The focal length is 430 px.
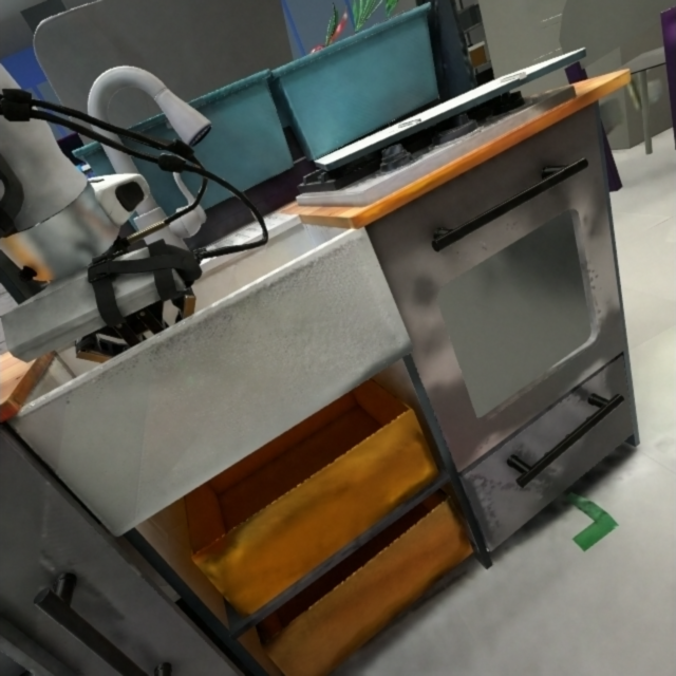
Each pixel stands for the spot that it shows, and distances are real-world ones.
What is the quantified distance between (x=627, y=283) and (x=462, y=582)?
92.0 cm

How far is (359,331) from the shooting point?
44.4cm

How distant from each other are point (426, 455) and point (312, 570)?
0.199m

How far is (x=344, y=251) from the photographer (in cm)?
41.5

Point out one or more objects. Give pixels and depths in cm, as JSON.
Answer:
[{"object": "white panel", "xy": [420, 121], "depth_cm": 45.0}, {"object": "faucet", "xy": [112, 83], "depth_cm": 46.2}, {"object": "window box", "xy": [383, 68], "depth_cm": 62.0}]

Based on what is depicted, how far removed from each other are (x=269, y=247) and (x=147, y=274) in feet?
0.758

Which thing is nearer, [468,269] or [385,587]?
[468,269]

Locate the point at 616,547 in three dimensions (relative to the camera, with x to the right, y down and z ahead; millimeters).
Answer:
(398, 300, 616)

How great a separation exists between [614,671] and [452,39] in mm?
849

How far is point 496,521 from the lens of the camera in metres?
0.627

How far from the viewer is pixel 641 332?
3.181 feet

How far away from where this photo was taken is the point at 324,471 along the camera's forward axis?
493 mm

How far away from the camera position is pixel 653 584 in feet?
1.843

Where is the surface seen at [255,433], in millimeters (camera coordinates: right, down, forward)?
(-83, 95, 430)

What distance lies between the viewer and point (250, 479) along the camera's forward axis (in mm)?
721

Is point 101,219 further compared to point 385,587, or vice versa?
point 385,587

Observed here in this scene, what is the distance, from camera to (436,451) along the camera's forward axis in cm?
56.3

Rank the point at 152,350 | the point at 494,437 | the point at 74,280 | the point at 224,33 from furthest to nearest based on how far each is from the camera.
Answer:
the point at 224,33 → the point at 494,437 → the point at 152,350 → the point at 74,280
